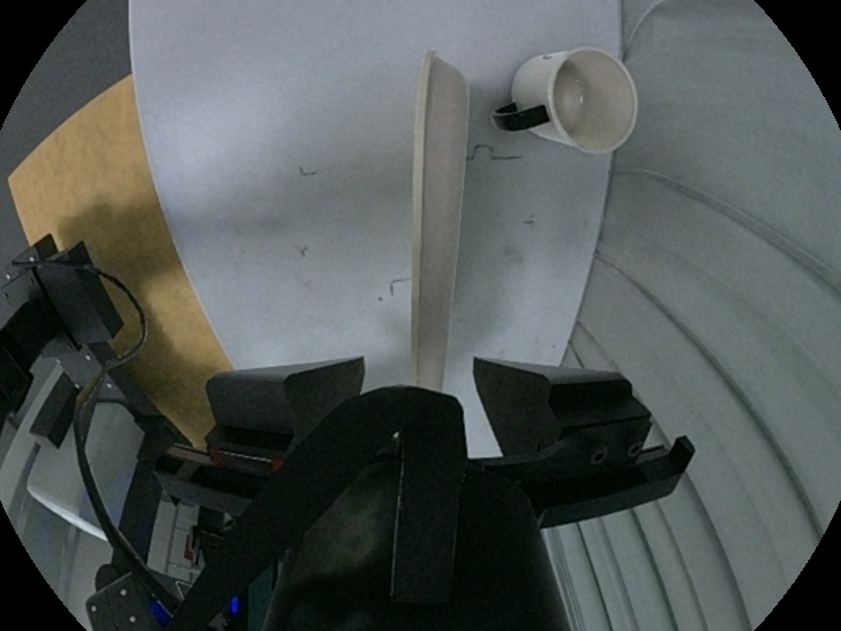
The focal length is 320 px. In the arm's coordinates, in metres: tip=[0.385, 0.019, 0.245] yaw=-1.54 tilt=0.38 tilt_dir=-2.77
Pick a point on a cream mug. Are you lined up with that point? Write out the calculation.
Cream mug: pixel (565, 95)
Spot straight below the gripper: (394, 218)
Error right in the picture ≈ 0.178 m
Error up in the picture ≈ 0.145 m
Picture right, in the arm's axes = (cos(yaw), sin(yaw)) = (cos(-1.54), sin(-1.54)) = (0.031, -1.000)
Picture up, in the arm's axes = (-sin(yaw), cos(yaw)) = (1.000, 0.031)
Move = error right × picture right + error up × picture up = 0.178 × (0.031, -1.000) + 0.145 × (1.000, 0.031) = (0.151, -0.174) m
Goal = tip + move = (0.385, 0.019) + (0.151, -0.174) = (0.536, -0.155) m
Length of the move = √(0.151² + (-0.174)²) = 0.230 m
Lined up (within 0.02 m)? 0.230 ≥ 0.02, so no
